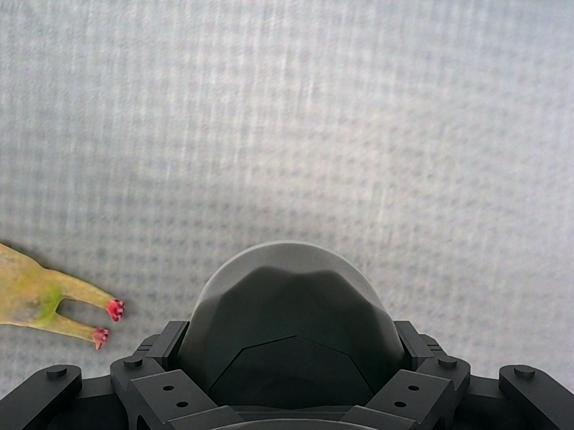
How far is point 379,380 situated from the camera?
0.459ft

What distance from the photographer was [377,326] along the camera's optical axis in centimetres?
14.9

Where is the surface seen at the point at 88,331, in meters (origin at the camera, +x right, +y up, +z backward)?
(-0.118, -0.069, -0.311)

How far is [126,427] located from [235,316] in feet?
0.132

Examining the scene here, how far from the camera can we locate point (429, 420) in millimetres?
106

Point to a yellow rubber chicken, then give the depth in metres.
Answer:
(22,298), 0.285 metres

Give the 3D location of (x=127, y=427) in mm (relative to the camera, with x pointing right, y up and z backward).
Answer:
(-42, -56, -138)

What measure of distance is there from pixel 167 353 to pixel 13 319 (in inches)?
7.06

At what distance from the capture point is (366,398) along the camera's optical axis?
13.8cm

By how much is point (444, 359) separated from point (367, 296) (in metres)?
0.032

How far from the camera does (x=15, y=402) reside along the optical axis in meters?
0.120

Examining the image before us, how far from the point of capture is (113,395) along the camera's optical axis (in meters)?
0.136

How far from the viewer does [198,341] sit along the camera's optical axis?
0.146 m

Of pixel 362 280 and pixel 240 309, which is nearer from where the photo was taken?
pixel 240 309

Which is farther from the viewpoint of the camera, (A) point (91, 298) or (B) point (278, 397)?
(A) point (91, 298)

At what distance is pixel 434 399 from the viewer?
0.110 metres

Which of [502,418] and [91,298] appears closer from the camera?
[502,418]
